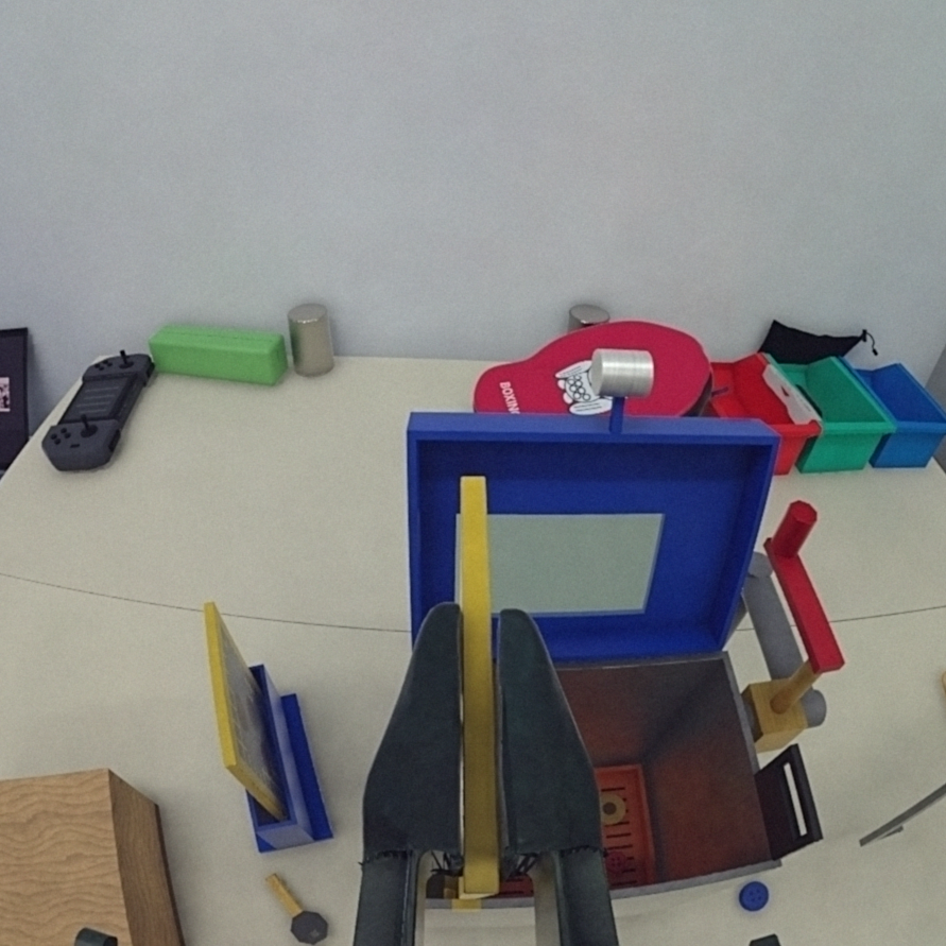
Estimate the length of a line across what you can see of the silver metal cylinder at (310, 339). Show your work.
Real size ~ 9.2 cm
Edges: (305, 303), (316, 376)
Size in the image = sqrt((316 - 305)**2 + (376 - 303)**2) = 74 px
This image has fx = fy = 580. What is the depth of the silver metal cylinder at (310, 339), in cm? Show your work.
Distance from the camera = focal length * real size / size in the image = 580 * 9.2 / 74 = 72.1 cm
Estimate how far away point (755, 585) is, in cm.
28.9
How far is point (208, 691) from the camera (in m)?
0.382
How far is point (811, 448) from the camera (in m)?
0.558
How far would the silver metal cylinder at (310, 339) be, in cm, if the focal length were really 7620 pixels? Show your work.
Distance from the camera = focal length * real size / size in the image = 7620 * 9.2 / 74 = 947.4 cm
